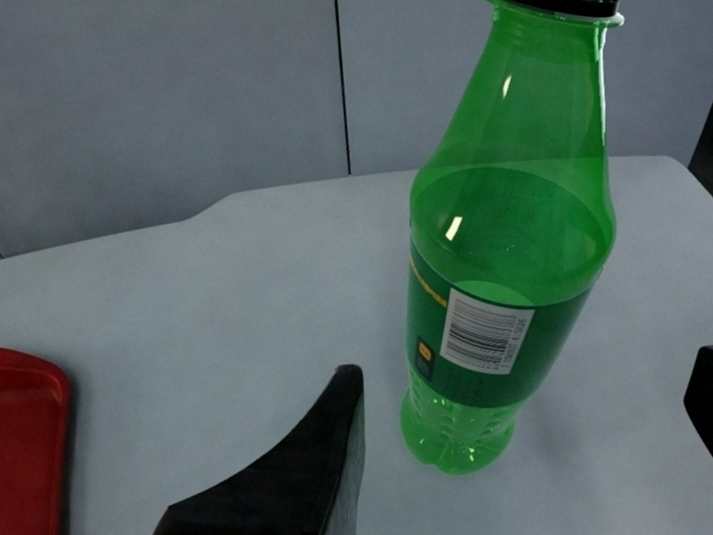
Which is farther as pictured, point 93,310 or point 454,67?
point 454,67

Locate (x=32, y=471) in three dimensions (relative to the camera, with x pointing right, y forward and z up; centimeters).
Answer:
(-21.4, 23.1, -13.0)

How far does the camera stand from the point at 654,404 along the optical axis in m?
0.247

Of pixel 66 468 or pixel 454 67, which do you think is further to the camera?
pixel 454 67

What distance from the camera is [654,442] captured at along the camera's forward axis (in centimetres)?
23.0

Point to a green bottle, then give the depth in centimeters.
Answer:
(527, 248), 10.4 centimeters

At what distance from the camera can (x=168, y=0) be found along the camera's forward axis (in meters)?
0.280

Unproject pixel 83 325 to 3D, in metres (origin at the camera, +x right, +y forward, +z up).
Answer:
(-0.213, 0.317, -0.043)

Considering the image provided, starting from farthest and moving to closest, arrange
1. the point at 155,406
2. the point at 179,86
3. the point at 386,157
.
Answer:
the point at 386,157
the point at 179,86
the point at 155,406

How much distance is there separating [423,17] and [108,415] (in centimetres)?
36.2

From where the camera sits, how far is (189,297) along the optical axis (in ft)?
1.084

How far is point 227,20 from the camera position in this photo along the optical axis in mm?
300

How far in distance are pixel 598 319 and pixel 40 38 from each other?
0.472 m

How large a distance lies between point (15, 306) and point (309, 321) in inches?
10.79

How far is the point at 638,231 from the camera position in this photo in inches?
13.96

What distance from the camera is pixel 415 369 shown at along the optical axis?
0.555 ft

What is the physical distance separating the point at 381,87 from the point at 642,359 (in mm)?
285

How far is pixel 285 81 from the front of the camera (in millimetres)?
343
